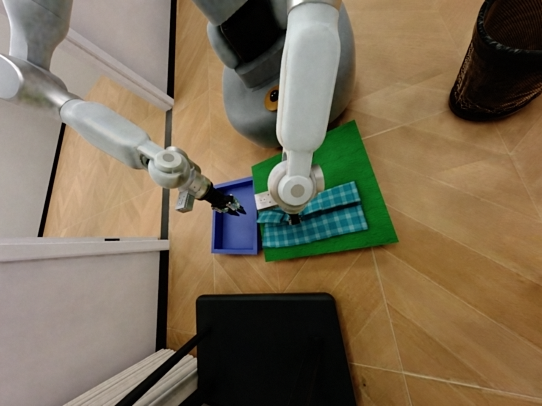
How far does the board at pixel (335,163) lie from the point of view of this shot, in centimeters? 65.5 cm.
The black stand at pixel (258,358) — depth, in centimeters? 68.2 cm.
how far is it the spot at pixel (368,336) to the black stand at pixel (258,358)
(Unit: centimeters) 42.0 cm.
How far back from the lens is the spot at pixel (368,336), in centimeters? 59.5 cm.
